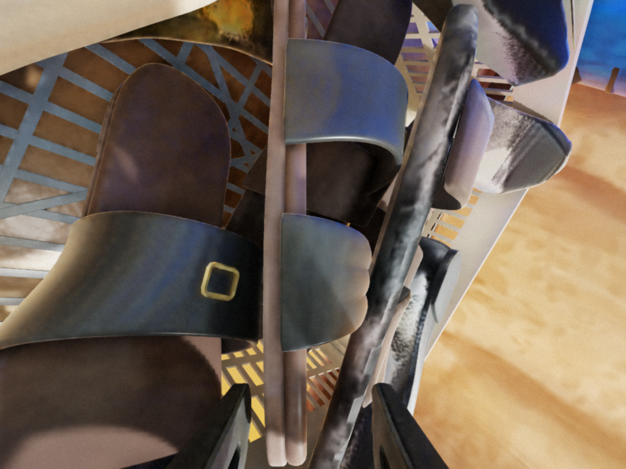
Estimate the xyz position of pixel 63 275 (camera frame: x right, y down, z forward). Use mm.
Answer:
(-65, 11, 75)

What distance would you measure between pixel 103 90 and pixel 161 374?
0.131 meters

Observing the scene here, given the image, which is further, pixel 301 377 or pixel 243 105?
pixel 243 105

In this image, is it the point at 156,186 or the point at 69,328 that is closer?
the point at 69,328

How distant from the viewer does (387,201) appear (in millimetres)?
230

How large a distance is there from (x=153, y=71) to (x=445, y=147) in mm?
127

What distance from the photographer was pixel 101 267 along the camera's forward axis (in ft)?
0.240

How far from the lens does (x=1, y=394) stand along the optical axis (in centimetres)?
7.1

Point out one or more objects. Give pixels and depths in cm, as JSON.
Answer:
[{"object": "brown sandal", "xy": [370, 111], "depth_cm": 8.8}, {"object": "shoe", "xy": [447, 183], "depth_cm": 10.3}, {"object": "white plastic basket", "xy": [51, 68], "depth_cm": 12.2}]

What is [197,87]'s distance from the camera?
146 mm

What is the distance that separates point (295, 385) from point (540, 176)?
29.2cm

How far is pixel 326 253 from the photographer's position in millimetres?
71

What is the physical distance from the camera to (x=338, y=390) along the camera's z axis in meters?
0.122

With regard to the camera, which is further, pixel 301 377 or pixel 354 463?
pixel 354 463

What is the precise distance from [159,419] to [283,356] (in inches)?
2.38

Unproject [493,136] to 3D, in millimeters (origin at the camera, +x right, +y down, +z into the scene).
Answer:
(140, -76, 224)

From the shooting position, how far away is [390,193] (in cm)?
22.9

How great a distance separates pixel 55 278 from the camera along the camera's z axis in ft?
0.250
